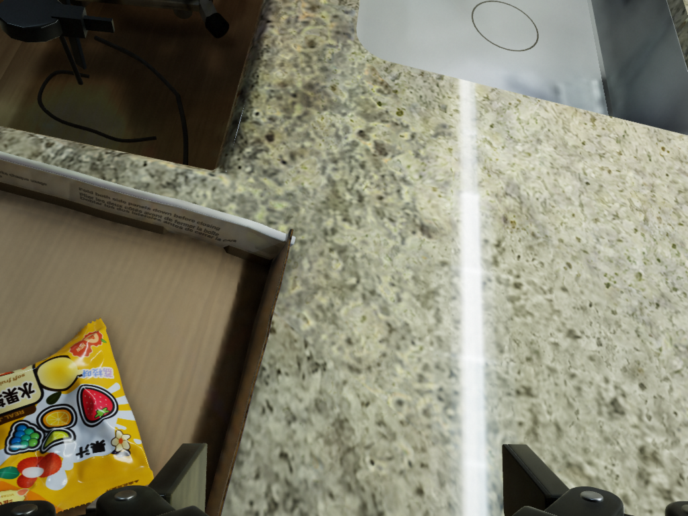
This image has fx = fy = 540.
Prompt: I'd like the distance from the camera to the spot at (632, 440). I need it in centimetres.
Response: 39.0 cm

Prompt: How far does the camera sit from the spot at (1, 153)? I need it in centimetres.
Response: 34.7 cm

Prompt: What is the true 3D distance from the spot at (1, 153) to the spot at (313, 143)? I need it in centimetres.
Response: 22.3 cm

